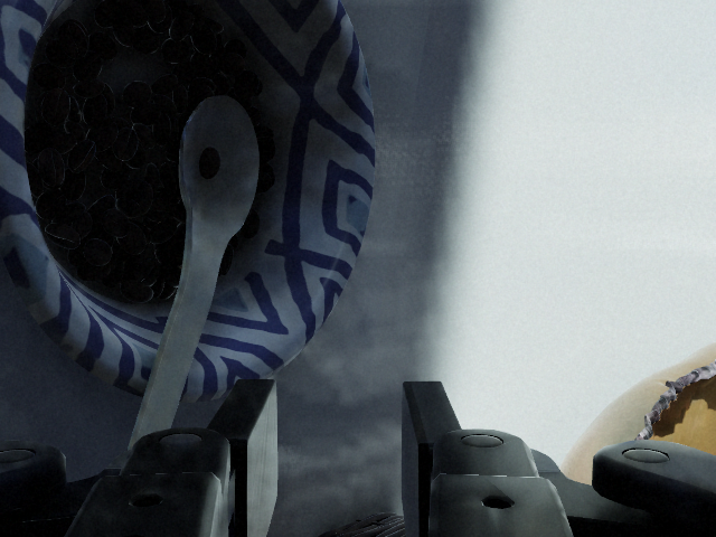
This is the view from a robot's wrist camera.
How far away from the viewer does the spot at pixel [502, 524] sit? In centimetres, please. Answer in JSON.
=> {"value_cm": 7}
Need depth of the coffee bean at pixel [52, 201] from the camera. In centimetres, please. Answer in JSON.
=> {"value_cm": 24}
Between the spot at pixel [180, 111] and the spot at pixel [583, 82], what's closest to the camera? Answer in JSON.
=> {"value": "spot at pixel [180, 111]"}
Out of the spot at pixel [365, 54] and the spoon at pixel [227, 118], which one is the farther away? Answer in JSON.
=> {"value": "spot at pixel [365, 54]"}
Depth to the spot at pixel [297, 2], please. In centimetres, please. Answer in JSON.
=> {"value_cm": 28}
